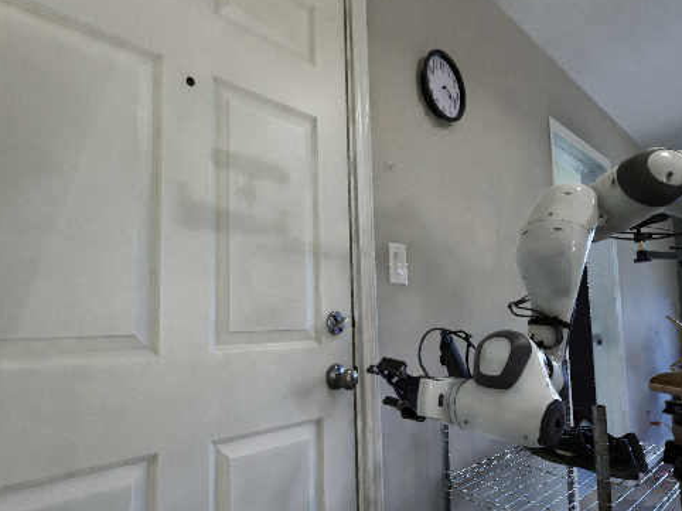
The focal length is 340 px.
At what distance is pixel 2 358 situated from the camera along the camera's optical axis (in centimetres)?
42.7

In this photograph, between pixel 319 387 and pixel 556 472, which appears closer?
pixel 319 387

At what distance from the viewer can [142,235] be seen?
602 mm

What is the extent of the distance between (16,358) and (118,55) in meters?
0.576

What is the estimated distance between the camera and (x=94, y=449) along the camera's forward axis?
473 millimetres

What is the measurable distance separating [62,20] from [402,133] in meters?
0.907

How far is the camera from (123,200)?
588 millimetres

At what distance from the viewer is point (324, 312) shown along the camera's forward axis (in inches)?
34.21

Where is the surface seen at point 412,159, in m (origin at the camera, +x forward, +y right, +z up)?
(1.209, 0.211, 0.292)

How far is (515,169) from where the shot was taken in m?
1.732

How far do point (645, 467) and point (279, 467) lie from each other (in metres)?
1.194

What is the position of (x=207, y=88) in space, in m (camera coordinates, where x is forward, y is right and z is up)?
(0.751, -0.303, 0.352)

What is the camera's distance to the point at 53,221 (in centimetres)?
50.5

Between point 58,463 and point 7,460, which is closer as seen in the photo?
point 7,460

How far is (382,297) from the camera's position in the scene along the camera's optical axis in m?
1.007

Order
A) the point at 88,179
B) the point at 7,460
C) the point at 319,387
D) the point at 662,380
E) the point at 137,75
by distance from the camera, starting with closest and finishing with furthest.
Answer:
the point at 7,460
the point at 88,179
the point at 137,75
the point at 319,387
the point at 662,380

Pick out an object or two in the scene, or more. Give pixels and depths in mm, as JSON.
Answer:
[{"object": "wire shoe rack", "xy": [599, 422], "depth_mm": 787}, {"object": "wall clock", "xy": [444, 75], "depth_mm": 1379}]

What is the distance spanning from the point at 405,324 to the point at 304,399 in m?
0.414
